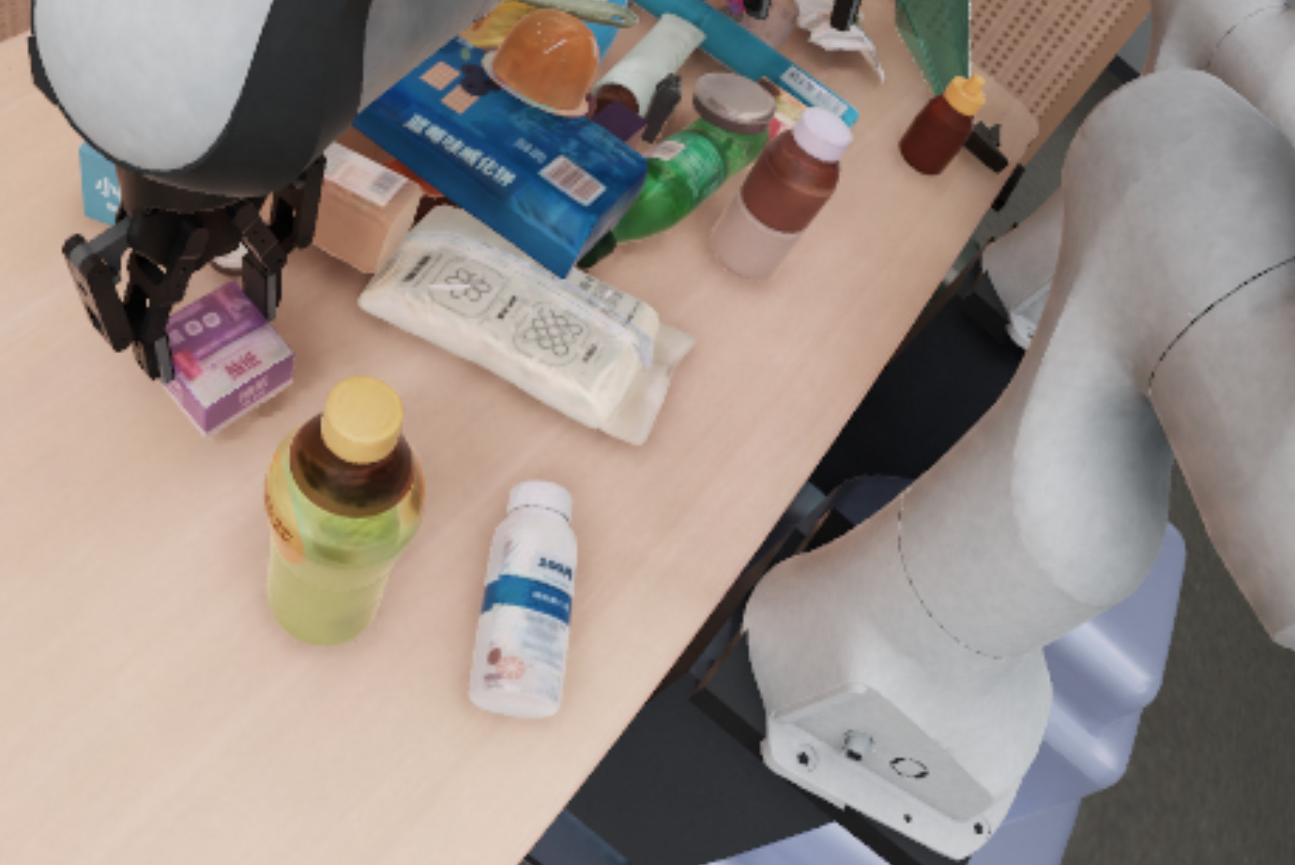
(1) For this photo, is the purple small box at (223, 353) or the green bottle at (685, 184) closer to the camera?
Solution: purple small box
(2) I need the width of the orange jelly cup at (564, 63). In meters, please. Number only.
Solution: 0.068
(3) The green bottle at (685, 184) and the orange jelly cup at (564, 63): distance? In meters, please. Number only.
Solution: 0.147
